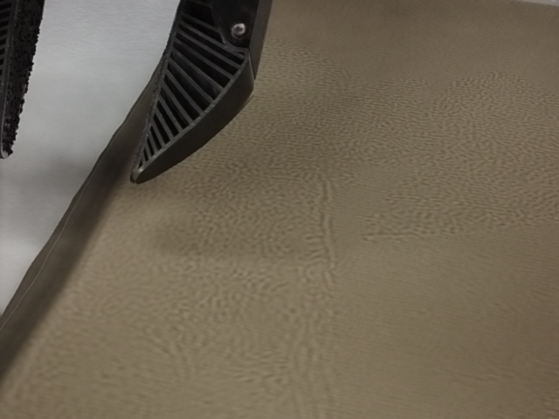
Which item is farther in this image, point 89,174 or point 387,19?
point 387,19

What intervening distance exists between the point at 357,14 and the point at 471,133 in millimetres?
100

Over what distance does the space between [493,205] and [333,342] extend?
10.0 cm

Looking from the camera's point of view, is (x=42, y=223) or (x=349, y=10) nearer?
(x=42, y=223)

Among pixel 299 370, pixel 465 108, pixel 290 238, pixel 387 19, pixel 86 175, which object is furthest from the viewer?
pixel 387 19

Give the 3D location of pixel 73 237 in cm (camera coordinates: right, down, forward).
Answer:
(-6.6, 0.9, 54.3)

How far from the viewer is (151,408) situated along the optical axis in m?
0.47

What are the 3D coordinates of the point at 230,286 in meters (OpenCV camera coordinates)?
(-0.015, 0.024, 0.525)

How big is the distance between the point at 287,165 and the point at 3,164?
0.10 meters

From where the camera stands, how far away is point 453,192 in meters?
0.58

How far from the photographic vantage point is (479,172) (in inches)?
23.32

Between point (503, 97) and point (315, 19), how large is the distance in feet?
0.30

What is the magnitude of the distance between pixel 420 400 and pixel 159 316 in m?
0.08

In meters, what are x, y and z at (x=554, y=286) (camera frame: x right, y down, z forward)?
(0.087, 0.024, 0.535)

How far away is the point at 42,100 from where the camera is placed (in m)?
0.63

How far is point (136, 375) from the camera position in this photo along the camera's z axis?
0.48 metres

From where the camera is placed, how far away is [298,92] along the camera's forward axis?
2.080 ft

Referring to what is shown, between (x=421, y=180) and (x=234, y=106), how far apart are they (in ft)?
0.25

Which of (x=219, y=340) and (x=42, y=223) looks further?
(x=42, y=223)

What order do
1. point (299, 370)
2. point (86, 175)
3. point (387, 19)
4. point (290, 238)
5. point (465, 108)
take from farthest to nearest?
point (387, 19) > point (465, 108) > point (86, 175) > point (290, 238) > point (299, 370)

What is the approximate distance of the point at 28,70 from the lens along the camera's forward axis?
0.57 meters

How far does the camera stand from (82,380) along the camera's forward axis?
48.2cm

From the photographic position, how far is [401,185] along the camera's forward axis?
0.58m
